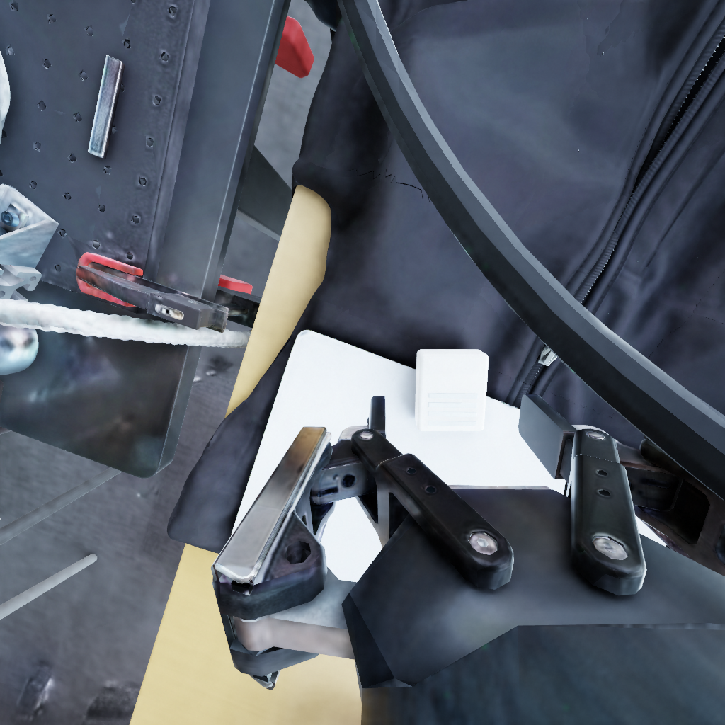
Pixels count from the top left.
camera-nearest of pixel <627, 537> and pixel <187, 385>: pixel <627, 537>
more distant: pixel <221, 110> or pixel <160, 399>: pixel <160, 399>
the flat bar at pixel <110, 71> range from camera: 20.1 centimetres
